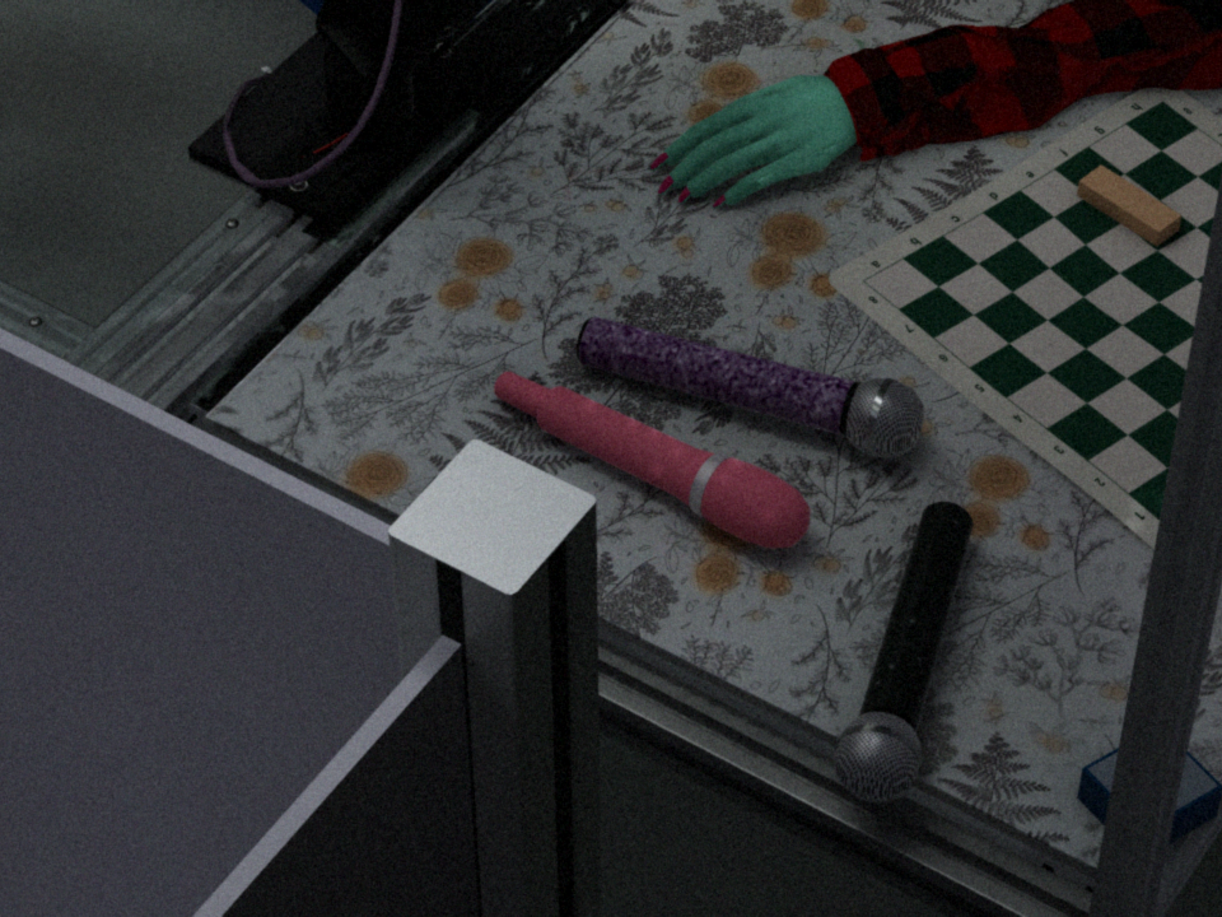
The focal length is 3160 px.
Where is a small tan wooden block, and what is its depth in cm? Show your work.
Location: (1158, 217)
Edge pixels: (1084, 177), (1174, 234)
Size in the image = √((1174 - 1084)² + (234 - 177)²) = 107 px
True size ≈ 7.8 cm
Distance from the camera = focal length × true size / size in the image = 3160 × 7.8 / 107 = 230.4 cm
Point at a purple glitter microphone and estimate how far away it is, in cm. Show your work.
Location: (852, 412)
Edge pixels: (584, 323), (921, 429)
Size in the image = √((921 - 584)² + (429 - 323)²) = 353 px
True size ≈ 24.5 cm
Distance from the camera = focal length × true size / size in the image = 3160 × 24.5 / 353 = 219.3 cm
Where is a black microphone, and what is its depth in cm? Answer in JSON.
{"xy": [868, 766], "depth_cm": 190.4}
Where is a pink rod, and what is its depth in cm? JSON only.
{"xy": [648, 457], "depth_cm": 208.0}
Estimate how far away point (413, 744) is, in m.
0.832
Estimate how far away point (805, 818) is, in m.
1.989
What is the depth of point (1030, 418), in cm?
214.2
